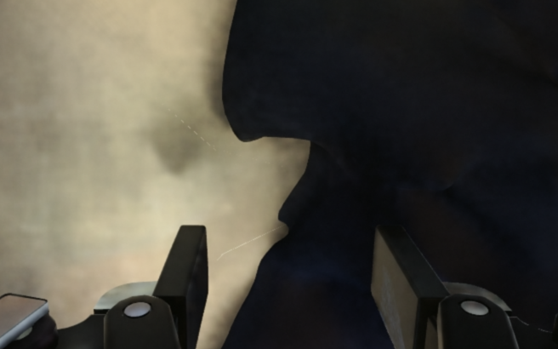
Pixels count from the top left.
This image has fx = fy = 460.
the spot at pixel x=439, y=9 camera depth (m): 0.147
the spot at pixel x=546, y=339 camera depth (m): 0.086
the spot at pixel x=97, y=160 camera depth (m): 0.197
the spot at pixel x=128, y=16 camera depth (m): 0.186
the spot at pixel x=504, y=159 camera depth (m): 0.129
